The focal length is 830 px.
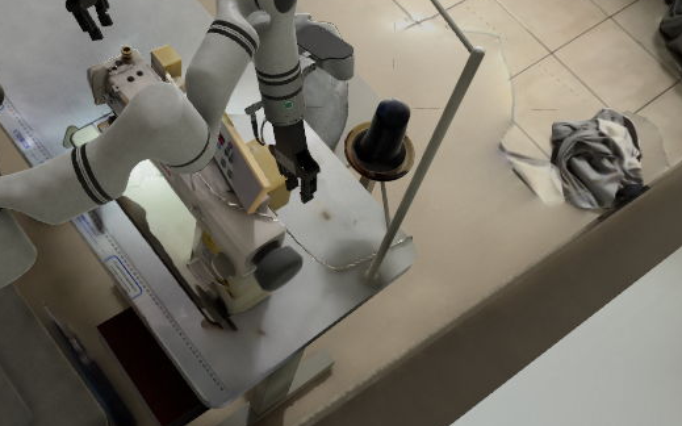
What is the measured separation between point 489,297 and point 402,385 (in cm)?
36.2

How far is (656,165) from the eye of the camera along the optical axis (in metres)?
2.838

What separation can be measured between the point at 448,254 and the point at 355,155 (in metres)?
1.148

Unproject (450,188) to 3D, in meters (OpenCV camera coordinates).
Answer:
(0.347, -0.077, 2.640)

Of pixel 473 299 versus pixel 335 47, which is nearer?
pixel 335 47

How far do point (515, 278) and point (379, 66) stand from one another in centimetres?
89.0

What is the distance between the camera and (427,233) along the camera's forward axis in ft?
8.343

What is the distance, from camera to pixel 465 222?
101.83 inches

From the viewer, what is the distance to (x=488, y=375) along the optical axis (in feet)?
7.692

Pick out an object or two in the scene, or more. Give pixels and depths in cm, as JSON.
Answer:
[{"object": "black thread cone", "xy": [385, 143], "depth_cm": 138.1}, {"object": "handwheel", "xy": [279, 258], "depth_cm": 126.5}, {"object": "thread stand", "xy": [473, 59], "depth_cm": 99.0}]

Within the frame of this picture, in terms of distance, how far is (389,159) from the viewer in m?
1.427

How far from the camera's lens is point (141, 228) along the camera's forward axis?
4.891 ft

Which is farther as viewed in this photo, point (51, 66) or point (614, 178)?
point (614, 178)

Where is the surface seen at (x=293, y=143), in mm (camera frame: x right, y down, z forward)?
(-64, -93, 1117)

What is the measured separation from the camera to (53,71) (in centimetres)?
162.6

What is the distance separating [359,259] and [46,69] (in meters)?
0.722

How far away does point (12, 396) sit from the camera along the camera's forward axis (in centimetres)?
175.5

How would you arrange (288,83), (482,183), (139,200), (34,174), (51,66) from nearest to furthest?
(34,174) → (288,83) → (139,200) → (51,66) → (482,183)
